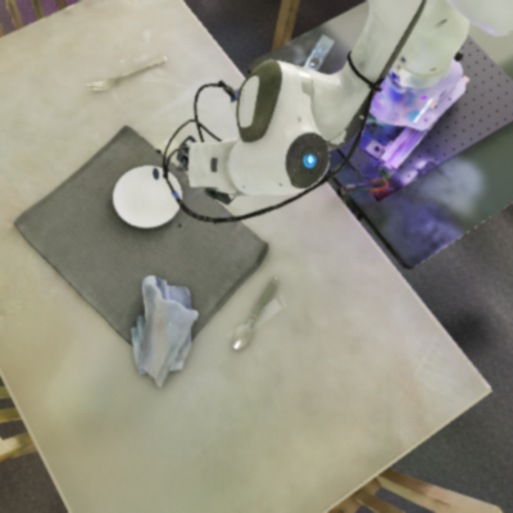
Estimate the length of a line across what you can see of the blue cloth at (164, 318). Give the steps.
True size ≈ 18.1 cm
Edges: (151, 376), (173, 286)
Size in pixels = sqrt((173 - 151)^2 + (376 - 286)^2) = 93 px
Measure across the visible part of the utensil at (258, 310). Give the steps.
True size ≈ 15.7 cm
Edges: (234, 347), (278, 281)
Size in pixels = sqrt((278 - 234)^2 + (347 - 281)^2) = 79 px
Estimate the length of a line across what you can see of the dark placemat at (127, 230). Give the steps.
True size ≈ 42.2 cm
Edges: (68, 177), (217, 311)
Size in pixels = sqrt((217 - 68)^2 + (311 - 177)^2) = 200 px
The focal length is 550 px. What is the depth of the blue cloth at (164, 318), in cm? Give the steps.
Depth = focal length * true size / size in pixels = 550 * 18.1 / 93 = 107.0 cm
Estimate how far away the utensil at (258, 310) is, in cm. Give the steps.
Depth = focal length * true size / size in pixels = 550 * 15.7 / 79 = 109.3 cm
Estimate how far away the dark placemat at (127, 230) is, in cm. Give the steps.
Depth = focal length * true size / size in pixels = 550 * 42.2 / 200 = 116.0 cm
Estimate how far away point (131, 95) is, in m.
1.23
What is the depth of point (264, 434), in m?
0.98
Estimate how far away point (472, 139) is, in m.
1.22
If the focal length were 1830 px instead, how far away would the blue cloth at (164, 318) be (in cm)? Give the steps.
Depth = focal length * true size / size in pixels = 1830 * 18.1 / 93 = 356.2 cm
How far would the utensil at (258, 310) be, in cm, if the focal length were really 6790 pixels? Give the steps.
Depth = focal length * true size / size in pixels = 6790 * 15.7 / 79 = 1349.4 cm
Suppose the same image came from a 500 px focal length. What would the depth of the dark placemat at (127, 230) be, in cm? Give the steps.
Depth = focal length * true size / size in pixels = 500 * 42.2 / 200 = 105.5 cm
